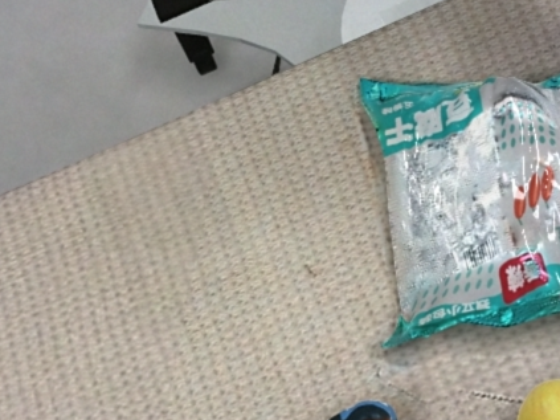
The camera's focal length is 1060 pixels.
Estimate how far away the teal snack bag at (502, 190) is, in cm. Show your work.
Actual span ≈ 19.0 cm
Edges: (493, 77), (513, 325)
Span in the image = √((513 − 493)² + (325 − 77)²) = 249 px
Distance = focal length × actual span ÷ span in the image = 1060 × 19.0 ÷ 249 = 80.9 cm
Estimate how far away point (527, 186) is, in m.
0.77
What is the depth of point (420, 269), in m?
0.79
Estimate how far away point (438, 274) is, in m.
0.78
